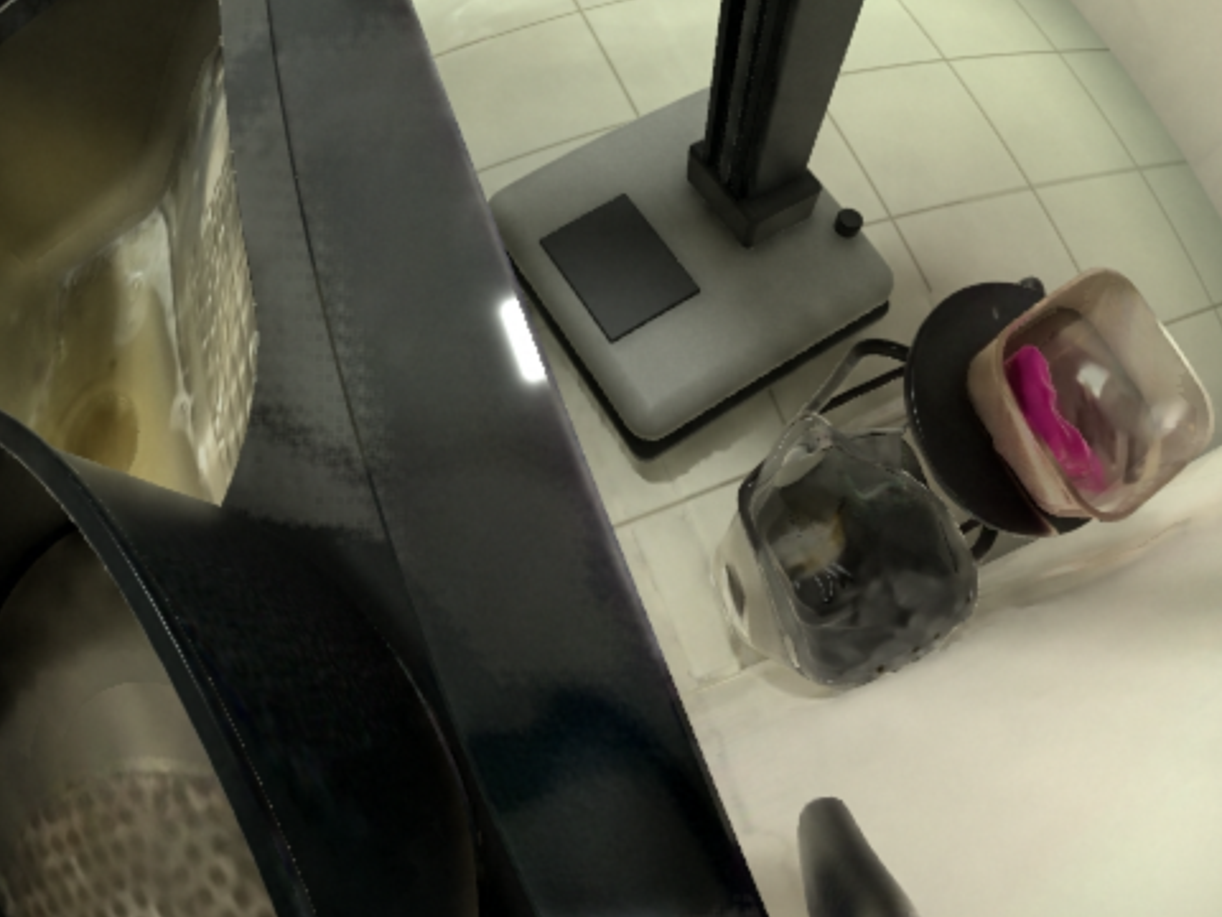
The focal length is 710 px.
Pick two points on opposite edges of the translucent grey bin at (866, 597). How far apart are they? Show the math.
Actual span ≈ 23.6 cm
Edge pixels: (776, 439), (892, 672)
Span in the image = √((892 - 776)² + (672 - 439)²) = 260 px
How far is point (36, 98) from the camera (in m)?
0.256
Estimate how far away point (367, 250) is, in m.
0.143
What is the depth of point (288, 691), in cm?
9.3
